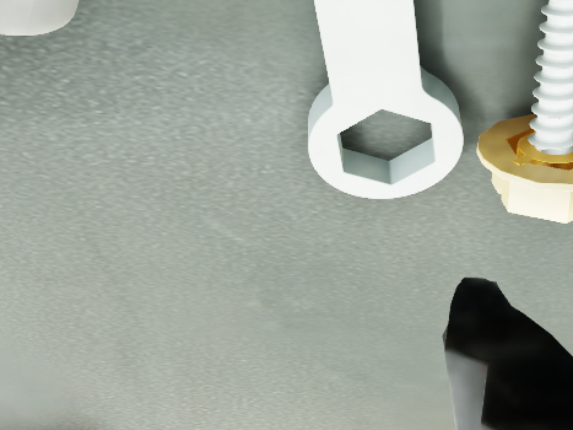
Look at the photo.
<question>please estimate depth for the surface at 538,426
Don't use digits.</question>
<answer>eighty-five millimetres</answer>
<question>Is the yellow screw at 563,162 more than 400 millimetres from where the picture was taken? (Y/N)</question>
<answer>N</answer>
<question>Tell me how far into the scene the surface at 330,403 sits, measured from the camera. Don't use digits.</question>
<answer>three hundred fifty-eight millimetres</answer>
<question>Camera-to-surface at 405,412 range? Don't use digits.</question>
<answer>three hundred sixty-two millimetres</answer>
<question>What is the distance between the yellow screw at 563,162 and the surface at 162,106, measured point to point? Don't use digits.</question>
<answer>ninety-eight millimetres</answer>
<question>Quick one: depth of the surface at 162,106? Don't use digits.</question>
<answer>two hundred fifty-three millimetres</answer>
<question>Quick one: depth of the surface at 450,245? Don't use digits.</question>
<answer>two hundred ninety-three millimetres</answer>
